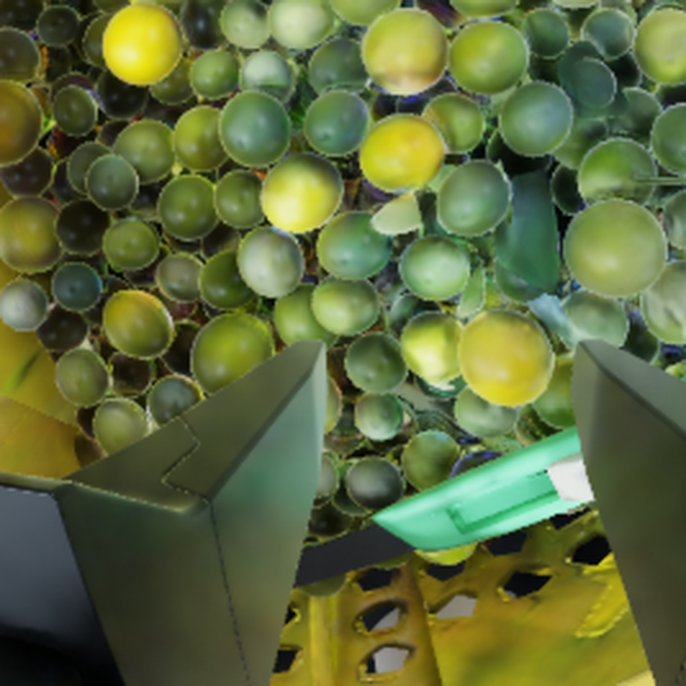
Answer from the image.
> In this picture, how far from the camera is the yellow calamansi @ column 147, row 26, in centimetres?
20.1
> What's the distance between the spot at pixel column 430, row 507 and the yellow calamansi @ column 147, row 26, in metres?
0.165
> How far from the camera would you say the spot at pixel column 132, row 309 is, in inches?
8.9
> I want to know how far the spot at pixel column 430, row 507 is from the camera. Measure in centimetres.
20.2
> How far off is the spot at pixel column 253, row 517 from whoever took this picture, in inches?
3.0
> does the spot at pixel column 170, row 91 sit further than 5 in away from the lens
Yes
